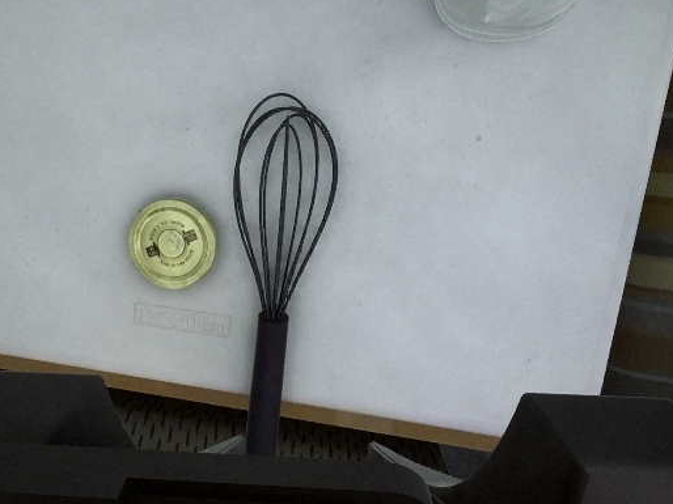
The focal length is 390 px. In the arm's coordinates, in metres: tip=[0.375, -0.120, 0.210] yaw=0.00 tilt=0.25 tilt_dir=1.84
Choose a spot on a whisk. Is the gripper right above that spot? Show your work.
Whisk: pixel (267, 411)
Spot straight below the gripper: (321, 317)
Error right in the picture ≈ -0.035 m
Error up in the picture ≈ -0.062 m
Picture right, in the arm's axes = (cos(yaw), sin(yaw)) = (cos(0.00), sin(0.00)) = (1.000, 0.000)
Picture up, in the arm's axes = (-sin(yaw), cos(yaw)) = (0.000, 1.000)
Move = error right × picture right + error up × picture up = -0.035 × (1.000, 0.000) + (-0.062) × (0.000, 1.000) = (-0.035, -0.062) m
Goal = tip + move = (0.375, -0.120) + (-0.035, -0.062) = (0.340, -0.182) m
Distance to move = √((-0.035)² + (-0.062)²) = 0.071 m
Lined up (within 0.02 m)? 0.071 ≥ 0.02, so no
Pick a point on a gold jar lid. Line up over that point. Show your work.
Gold jar lid: pixel (181, 241)
Spot straight below the gripper: (321, 317)
Error right in the picture ≈ -0.101 m
Error up in the picture ≈ 0.054 m
Picture right, in the arm's axes = (cos(yaw), sin(yaw)) = (cos(0.00), sin(0.00)) = (1.000, 0.000)
Picture up, in the arm's axes = (-sin(yaw), cos(yaw)) = (0.000, 1.000)
Move = error right × picture right + error up × picture up = -0.101 × (1.000, 0.000) + 0.054 × (0.000, 1.000) = (-0.101, 0.054) m
Goal = tip + move = (0.375, -0.120) + (-0.101, 0.054) = (0.274, -0.066) m
Distance to move = √((-0.101)² + 0.054²) = 0.115 m
Already lined up (within 0.02 m)? 0.115 ≥ 0.02, so no
